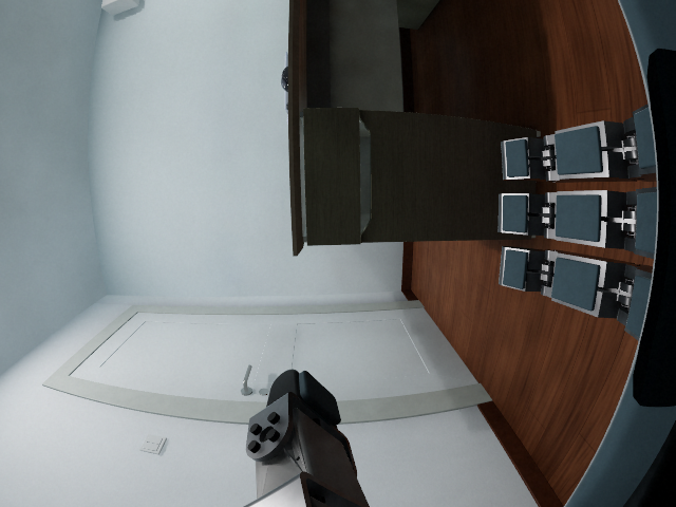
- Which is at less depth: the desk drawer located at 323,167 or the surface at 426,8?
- the desk drawer located at 323,167
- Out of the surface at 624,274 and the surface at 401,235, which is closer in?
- the surface at 624,274
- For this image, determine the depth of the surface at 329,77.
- 1093 mm
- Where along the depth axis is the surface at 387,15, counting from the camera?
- 1110 mm
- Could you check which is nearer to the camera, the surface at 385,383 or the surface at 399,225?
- the surface at 399,225
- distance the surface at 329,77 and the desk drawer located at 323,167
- 655 mm
